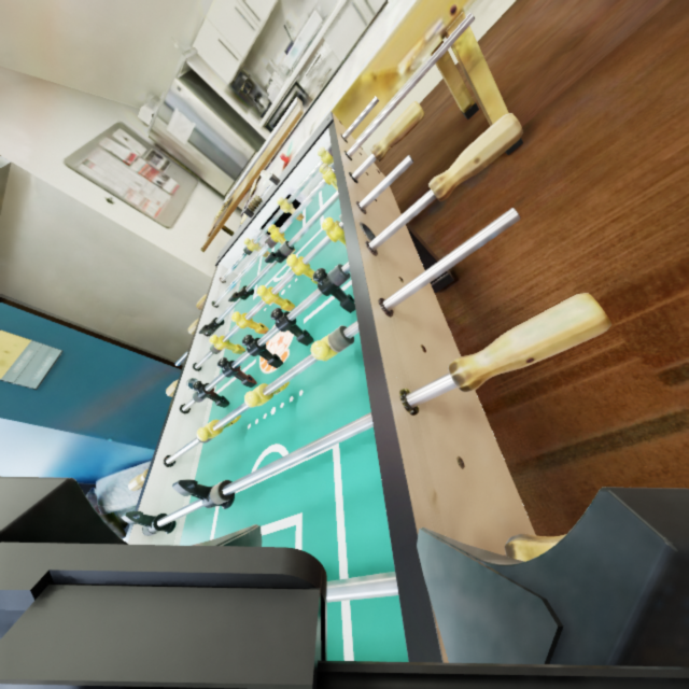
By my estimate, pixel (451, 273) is 1470 millimetres from the camera.
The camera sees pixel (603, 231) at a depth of 1046 millimetres.
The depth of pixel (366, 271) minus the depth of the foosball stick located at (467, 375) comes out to 167 millimetres.
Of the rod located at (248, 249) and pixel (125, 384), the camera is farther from pixel (125, 384).
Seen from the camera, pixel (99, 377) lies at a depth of 1619 millimetres.
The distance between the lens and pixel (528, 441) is 938 millimetres.
